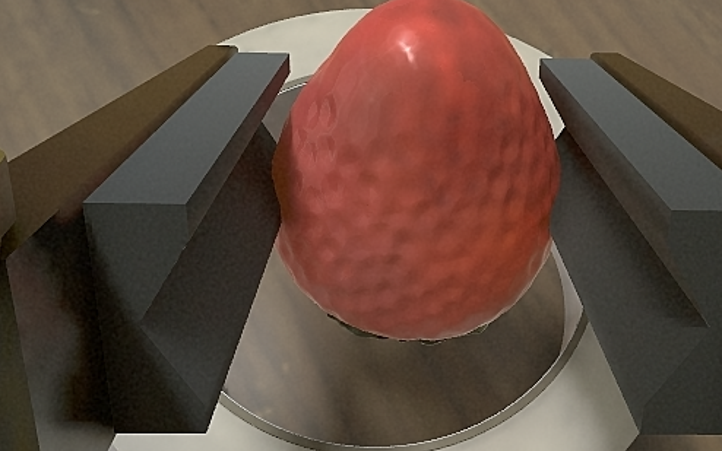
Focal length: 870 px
Between the surface at (111, 129) and the red strawberry seen at (402, 189), the one closer to the camera is the surface at (111, 129).
The surface at (383, 213) lies at roughly 4.2 in from the camera.
The surface at (35, 191) sits 2.6 in from the camera.
The red strawberry seen at (402, 189) and the surface at (383, 213) sit about 0.2 in from each other.
